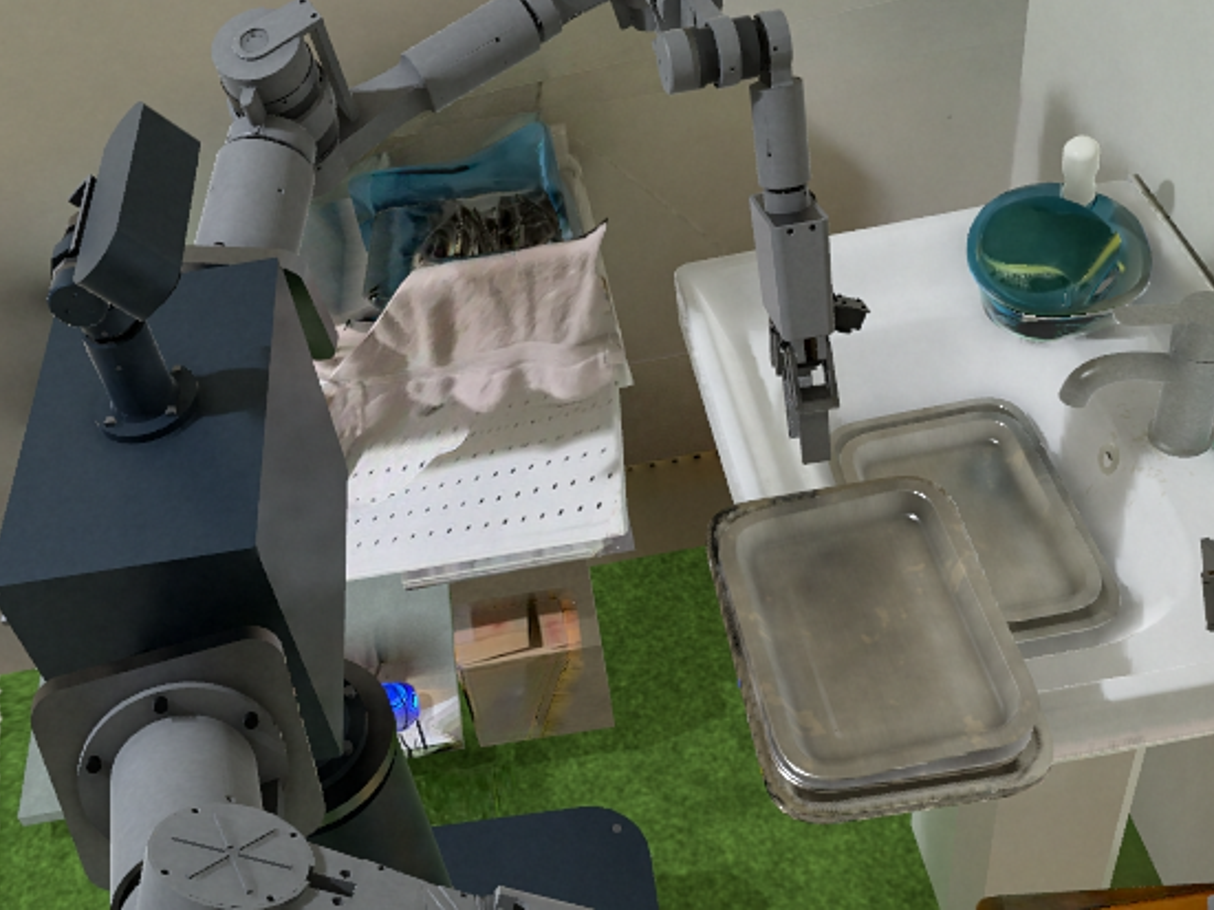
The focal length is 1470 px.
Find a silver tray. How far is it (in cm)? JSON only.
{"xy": [937, 670], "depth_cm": 108.3}
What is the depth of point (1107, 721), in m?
1.118
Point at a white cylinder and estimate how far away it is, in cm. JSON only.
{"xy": [1078, 164], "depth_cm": 138.9}
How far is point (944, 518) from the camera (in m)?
1.157
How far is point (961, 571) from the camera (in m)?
1.120
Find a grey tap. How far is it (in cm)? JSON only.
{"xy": [1186, 371], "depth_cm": 126.0}
